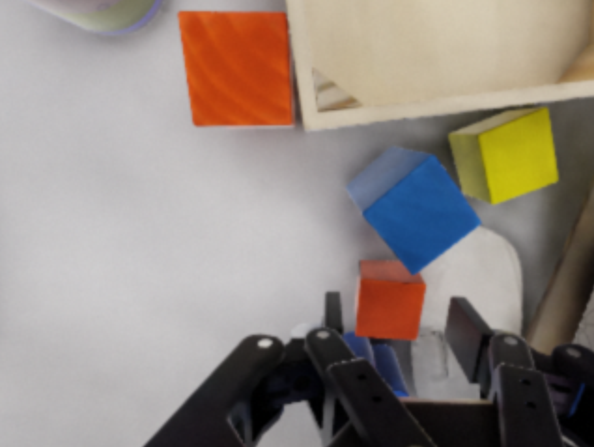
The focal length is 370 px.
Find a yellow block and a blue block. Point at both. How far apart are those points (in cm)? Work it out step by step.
Yellow block: pixel (503, 169), depth ~ 15.0 cm
Blue block: pixel (402, 208), depth ~ 12.2 cm
Difference in the image plane ~ 4.9 cm
Depth difference = 15.0 - 12.2 = 2.8 cm
Distance = sqrt(difference in the image plane**2 + depth difference**2) = sqrt(4.9**2 + 2.8**2) = 5.6 cm
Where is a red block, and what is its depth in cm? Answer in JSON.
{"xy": [395, 307], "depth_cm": 16.8}
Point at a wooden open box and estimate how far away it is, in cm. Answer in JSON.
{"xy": [449, 30], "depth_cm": 15.5}
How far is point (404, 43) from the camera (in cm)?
15.5
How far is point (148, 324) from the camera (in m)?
0.193
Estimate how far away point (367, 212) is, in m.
0.122
